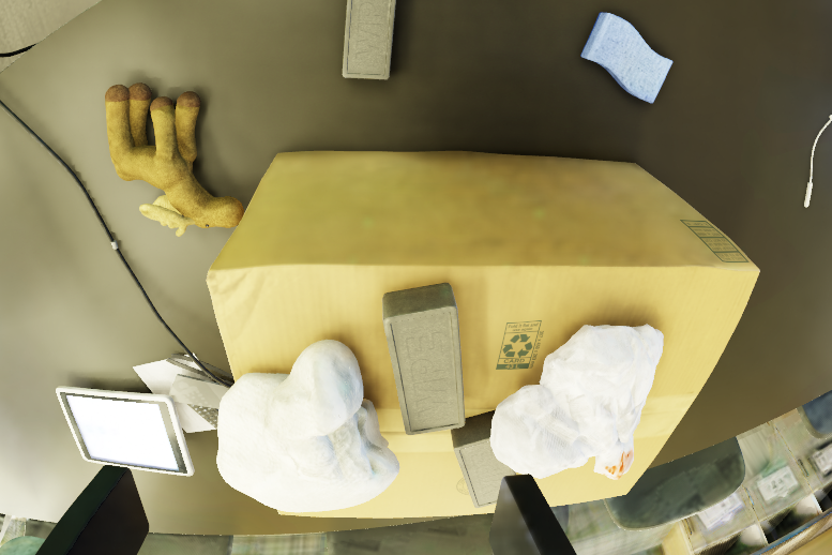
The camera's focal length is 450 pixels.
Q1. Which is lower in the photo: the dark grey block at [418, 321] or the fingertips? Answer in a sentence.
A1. In the photo, the fingertips appear lower than the dark grey block at [418, 321].

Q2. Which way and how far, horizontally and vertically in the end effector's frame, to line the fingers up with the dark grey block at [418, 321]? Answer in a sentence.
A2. In the end effector's frame, pointing the fingers straight at the dark grey block at [418, 321] calls for a shift of 5.1cm right and 2.5cm down.

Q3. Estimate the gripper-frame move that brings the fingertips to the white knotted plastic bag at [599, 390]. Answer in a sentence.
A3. In the end effector's frame, the offset from the fingertips to the white knotted plastic bag at [599, 390] is 19.0cm right, 7.7cm down and 17.3cm forward.

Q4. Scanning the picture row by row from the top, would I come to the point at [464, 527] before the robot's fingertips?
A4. No.

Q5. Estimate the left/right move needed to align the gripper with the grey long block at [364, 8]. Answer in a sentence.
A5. Compared with the fingertips, the grey long block at [364, 8] sits off to the side by 2.0cm right.

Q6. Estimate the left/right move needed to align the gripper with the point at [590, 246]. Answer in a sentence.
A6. Compared with the fingertips, the point at [590, 246] sits off to the side by 19.4cm right.

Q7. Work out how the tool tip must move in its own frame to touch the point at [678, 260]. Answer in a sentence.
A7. The hand-frame displacement from the fingertips to the point at [678, 260] is 27.0cm right, 1.6cm up and 20.2cm forward.

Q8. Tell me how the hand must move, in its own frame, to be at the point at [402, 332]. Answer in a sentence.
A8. Using the gripper's own axes, the move from the fingertips to the point at [402, 332] is 4.1cm right, 3.4cm down and 18.9cm forward.

